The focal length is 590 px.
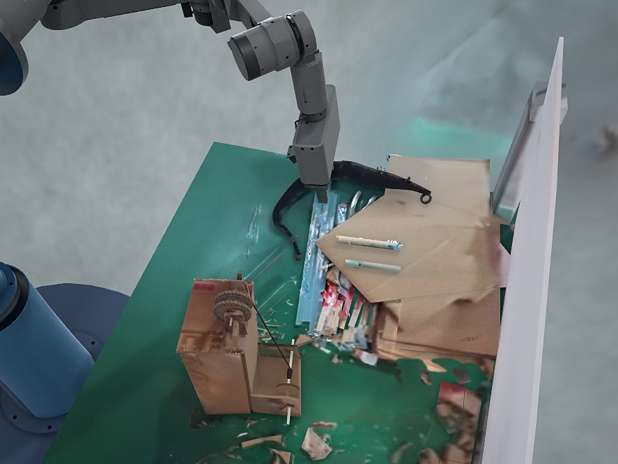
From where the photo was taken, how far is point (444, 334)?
3.173 ft

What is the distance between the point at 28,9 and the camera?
842 millimetres

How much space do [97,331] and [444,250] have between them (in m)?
0.876

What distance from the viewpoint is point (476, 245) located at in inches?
41.93

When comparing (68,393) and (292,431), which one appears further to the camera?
(68,393)

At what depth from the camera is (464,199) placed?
1.130 meters

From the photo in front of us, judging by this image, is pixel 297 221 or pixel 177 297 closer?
pixel 177 297

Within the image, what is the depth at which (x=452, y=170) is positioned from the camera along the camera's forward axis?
1.174 meters

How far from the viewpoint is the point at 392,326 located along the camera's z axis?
98.1cm

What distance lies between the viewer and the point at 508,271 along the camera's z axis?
1.034 metres

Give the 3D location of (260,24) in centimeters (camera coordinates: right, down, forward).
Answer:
(-6.3, -27.4, 78.2)

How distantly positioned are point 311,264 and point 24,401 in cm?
70.3

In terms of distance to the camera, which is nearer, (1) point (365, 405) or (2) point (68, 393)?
(1) point (365, 405)

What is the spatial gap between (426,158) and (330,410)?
0.552 metres

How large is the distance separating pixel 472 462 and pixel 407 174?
549 mm

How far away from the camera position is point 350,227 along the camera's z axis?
1.088 meters

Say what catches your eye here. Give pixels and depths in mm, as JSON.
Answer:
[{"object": "flat cardboard sheet", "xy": [431, 241], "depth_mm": 1071}, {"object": "cardboard tower model", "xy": [236, 363], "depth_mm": 741}, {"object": "long blue strips", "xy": [325, 212], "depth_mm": 1118}]

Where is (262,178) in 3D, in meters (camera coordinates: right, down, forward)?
(-0.093, -0.105, 1.174)
